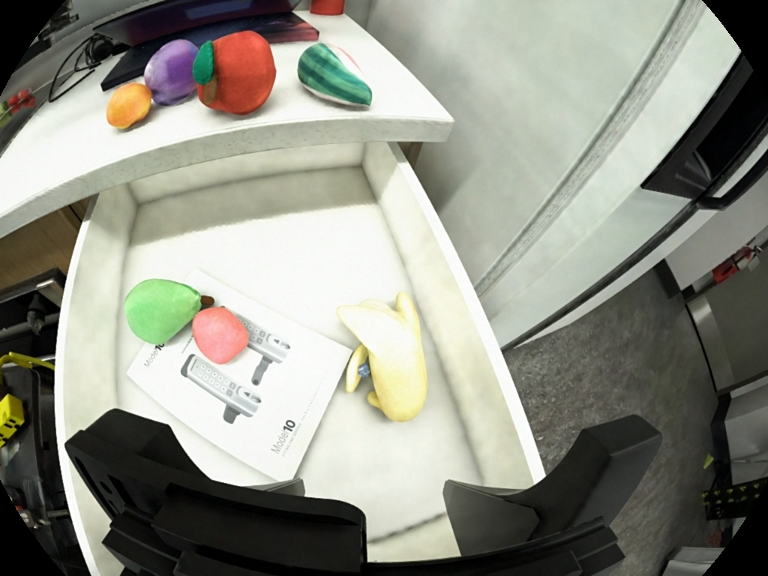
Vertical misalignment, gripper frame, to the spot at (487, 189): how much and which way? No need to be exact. up: 0.18 m
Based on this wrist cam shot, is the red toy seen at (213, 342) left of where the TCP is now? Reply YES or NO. YES
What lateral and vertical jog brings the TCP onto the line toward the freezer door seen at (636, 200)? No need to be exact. right: 0.24 m, up: 0.17 m
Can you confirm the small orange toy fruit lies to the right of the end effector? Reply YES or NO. NO
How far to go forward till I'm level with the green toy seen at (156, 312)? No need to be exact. about 0.11 m
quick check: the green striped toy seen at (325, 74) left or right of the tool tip left
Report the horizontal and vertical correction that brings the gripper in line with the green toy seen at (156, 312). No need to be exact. left: 0.21 m, up: 0.06 m
